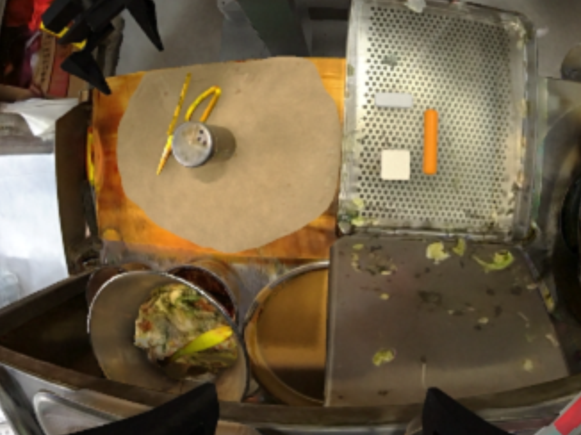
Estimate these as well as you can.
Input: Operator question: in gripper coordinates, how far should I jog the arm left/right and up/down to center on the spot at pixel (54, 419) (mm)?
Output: To center the spot at pixel (54, 419) on the tool axis, the gripper moves 218 millimeters to the left and 119 millimeters down.
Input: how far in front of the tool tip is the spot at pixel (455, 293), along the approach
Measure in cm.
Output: 30.4 centimeters forward.
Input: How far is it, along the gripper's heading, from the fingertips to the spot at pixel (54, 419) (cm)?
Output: 4.9 centimeters from the fingertips.
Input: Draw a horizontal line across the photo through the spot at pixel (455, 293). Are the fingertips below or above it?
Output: The fingertips appear below the spot at pixel (455, 293) in the photo.
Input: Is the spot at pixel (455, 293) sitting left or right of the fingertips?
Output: The spot at pixel (455, 293)? right.
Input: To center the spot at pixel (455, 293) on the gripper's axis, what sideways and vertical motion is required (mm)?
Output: Go 151 millimeters to the right and 105 millimeters down.
